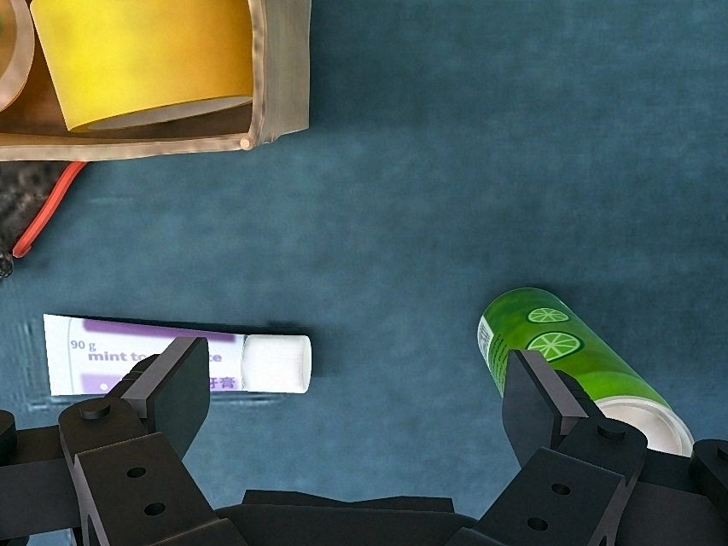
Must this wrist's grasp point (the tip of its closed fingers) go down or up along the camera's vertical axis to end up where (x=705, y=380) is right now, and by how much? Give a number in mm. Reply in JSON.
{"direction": "down", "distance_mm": 40}

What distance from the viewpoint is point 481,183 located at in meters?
0.327

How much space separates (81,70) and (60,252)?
15.0 cm

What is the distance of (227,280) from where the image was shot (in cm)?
34.4

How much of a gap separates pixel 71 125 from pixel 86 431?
0.613ft

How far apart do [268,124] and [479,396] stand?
23.8 cm

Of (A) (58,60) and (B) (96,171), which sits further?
(B) (96,171)

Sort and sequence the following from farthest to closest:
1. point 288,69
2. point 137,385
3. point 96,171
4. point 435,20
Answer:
point 96,171
point 435,20
point 288,69
point 137,385

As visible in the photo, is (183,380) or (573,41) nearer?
(183,380)

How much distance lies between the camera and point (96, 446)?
0.305ft

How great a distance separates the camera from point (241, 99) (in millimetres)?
294

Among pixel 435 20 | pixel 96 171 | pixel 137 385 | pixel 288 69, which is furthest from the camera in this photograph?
pixel 96 171

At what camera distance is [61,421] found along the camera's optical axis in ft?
0.328

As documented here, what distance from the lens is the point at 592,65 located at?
0.310 metres

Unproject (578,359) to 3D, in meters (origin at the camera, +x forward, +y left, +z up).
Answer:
(0.234, -0.087, -0.035)

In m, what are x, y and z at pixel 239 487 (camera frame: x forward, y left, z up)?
(0.379, 0.082, -0.141)

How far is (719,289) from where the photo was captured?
1.113 feet

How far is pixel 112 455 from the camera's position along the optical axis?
0.269 ft

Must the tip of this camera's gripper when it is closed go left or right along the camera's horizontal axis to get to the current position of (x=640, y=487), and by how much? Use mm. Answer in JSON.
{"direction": "right", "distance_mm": 49}

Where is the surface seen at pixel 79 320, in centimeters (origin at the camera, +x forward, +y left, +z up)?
(34.5, 17.0, -2.8)

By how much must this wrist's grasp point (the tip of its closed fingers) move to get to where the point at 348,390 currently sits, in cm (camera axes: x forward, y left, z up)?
(20.8, 0.8, -4.7)

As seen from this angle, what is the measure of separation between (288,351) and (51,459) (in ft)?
0.735

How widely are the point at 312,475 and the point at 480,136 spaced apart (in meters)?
0.236

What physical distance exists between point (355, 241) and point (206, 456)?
0.565 feet

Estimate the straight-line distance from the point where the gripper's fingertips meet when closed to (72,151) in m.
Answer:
0.109

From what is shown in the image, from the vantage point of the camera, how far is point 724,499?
0.089 m
